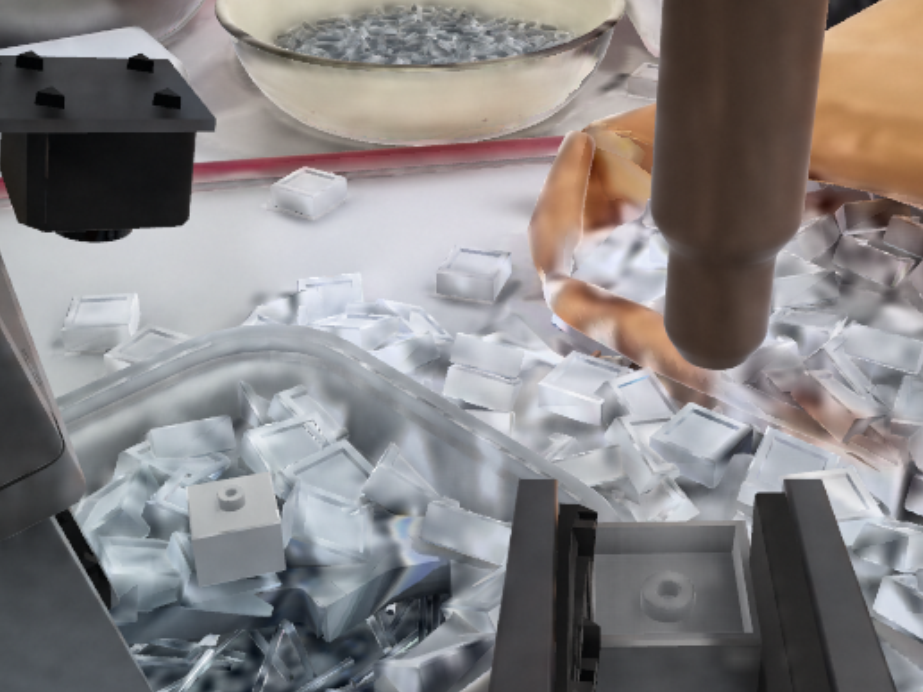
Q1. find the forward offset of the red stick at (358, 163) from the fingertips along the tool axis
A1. 377 mm

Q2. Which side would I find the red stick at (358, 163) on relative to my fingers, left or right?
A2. Left

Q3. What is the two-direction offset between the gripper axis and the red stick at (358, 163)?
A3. 93 mm left, then 122 mm down

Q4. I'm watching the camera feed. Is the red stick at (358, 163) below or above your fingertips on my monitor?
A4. Above

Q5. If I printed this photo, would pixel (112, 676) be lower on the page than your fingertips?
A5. Yes

